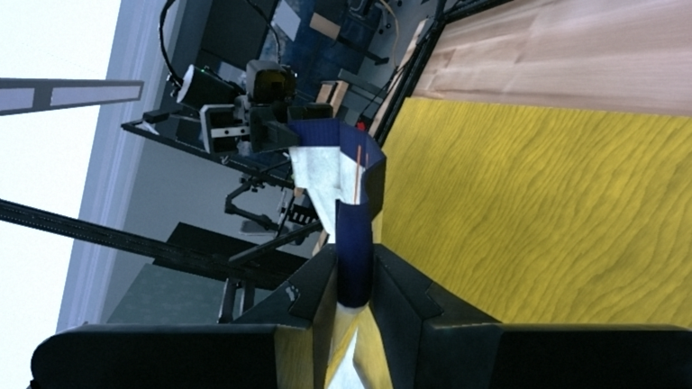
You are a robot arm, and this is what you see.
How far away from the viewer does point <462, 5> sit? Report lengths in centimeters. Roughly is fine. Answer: Looks like 55 centimeters.
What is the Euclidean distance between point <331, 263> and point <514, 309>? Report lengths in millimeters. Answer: approx 130 millimeters
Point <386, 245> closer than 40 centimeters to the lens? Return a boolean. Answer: True
